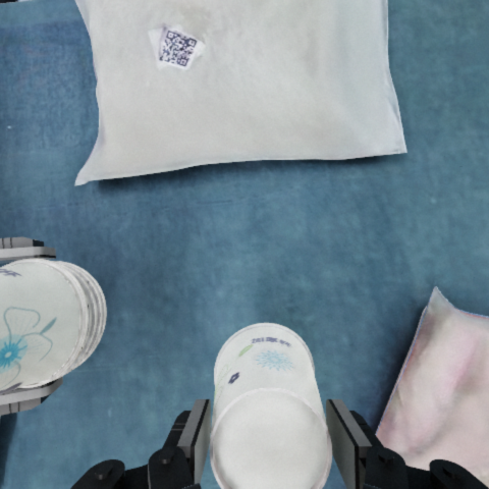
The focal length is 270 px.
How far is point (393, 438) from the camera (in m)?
0.26
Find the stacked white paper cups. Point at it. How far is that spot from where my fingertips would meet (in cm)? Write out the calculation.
Where the fingertips would meet: pixel (268, 420), depth: about 13.4 cm
Stacked white paper cups: pixel (278, 441), depth: about 12.1 cm
Forward = object depth - fingertip depth = 12.1 - 13.4 = -1.3 cm
Right of the fingertips: about 0.4 cm
Down from the fingertips: about 0.0 cm
Distance = sqrt(forward^2 + right^2 + down^2) = sqrt((-1.3)^2 + 0.4^2 + 0.0^2) = 1.4 cm
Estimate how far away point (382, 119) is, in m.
0.28
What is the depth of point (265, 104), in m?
0.27
